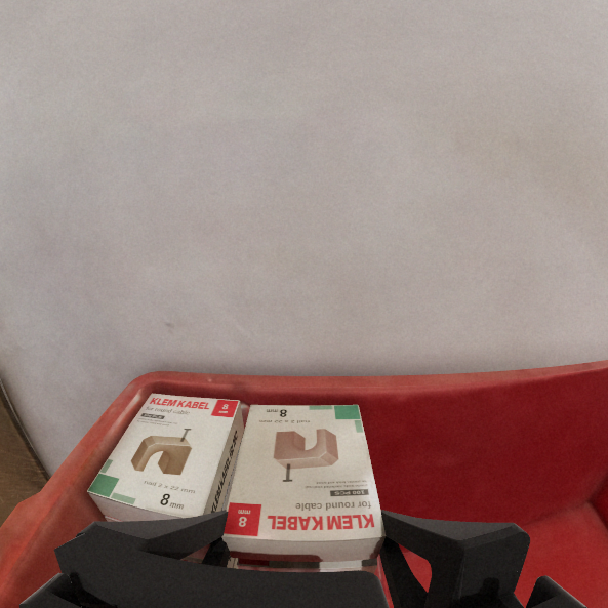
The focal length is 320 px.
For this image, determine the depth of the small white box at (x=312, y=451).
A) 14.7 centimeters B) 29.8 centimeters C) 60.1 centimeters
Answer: A
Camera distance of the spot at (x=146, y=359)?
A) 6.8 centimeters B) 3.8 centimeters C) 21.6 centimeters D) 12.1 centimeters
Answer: C
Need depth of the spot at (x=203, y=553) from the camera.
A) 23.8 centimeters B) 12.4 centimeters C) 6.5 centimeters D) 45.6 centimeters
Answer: B
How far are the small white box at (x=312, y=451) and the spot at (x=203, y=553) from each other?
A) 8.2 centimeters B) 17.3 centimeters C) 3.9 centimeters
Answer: A
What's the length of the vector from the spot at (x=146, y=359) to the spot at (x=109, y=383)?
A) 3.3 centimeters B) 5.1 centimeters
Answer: B
